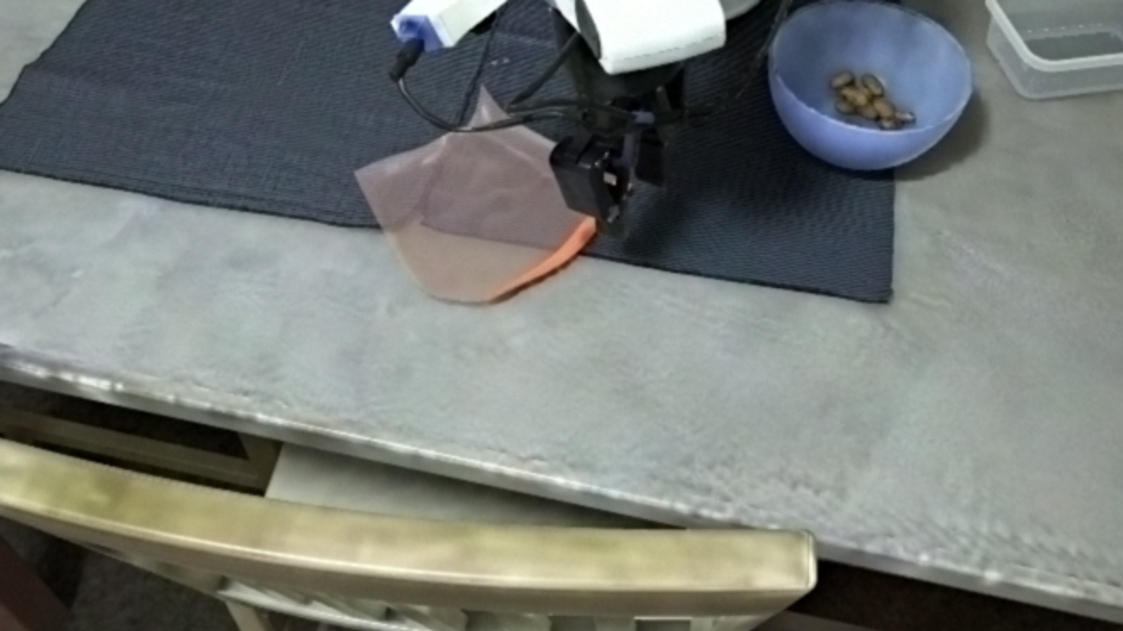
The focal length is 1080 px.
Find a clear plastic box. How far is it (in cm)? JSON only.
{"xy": [1044, 19], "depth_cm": 93.8}
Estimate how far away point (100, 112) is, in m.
0.809
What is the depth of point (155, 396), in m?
0.665
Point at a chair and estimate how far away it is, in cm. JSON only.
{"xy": [345, 572], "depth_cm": 47.5}
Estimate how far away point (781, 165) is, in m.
0.820
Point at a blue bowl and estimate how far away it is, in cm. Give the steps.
Pixel: (801, 78)
Endpoints: (770, 83), (973, 83)
Apparent size = 973 − 770 = 203 px
Real size ≈ 15.0 cm
Distance = focal length × real size ÷ apparent size = 1080 × 15.0 ÷ 203 = 79.8 cm
